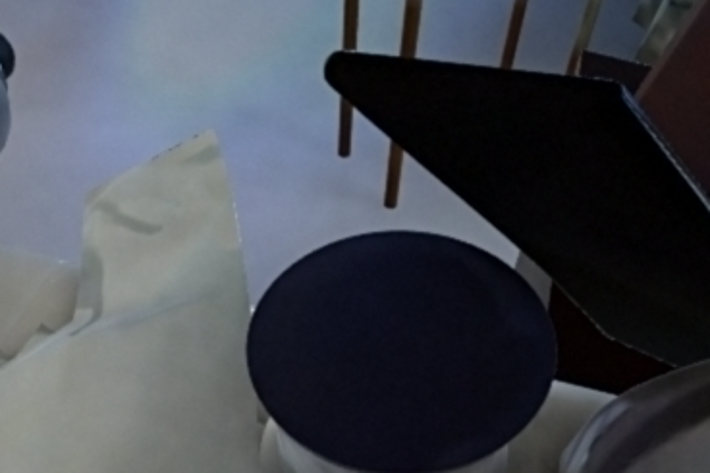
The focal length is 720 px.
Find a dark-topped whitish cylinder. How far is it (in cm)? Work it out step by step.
Location: (423, 441)
Opposite edges: (270, 417), (551, 382)
Apparent span = √((551 - 270)² + (417 - 382)²) = 283 px
Physical span ≈ 5.4 cm
Depth = focal length × physical span / apparent span = 720 × 5.4 / 283 = 13.7 cm
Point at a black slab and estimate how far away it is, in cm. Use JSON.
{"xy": [575, 199], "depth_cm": 15.9}
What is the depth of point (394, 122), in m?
0.14
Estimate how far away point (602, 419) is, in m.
0.18
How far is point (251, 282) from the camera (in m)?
1.43
